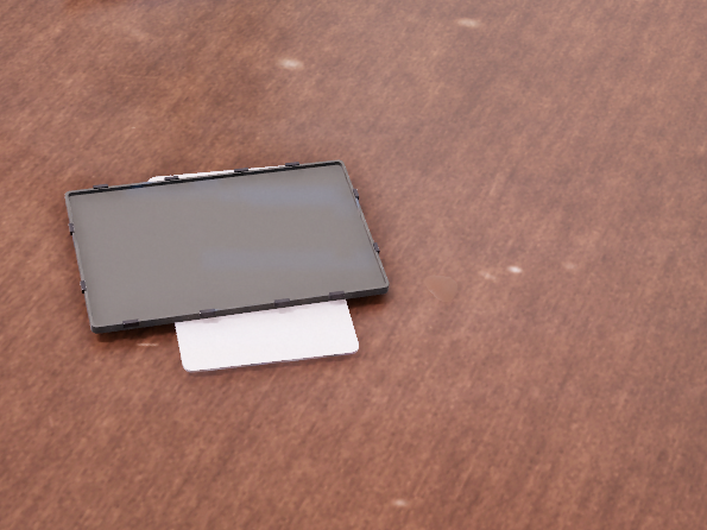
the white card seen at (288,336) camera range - 19 inches
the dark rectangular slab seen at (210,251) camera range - 20 inches
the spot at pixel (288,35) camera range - 23 inches
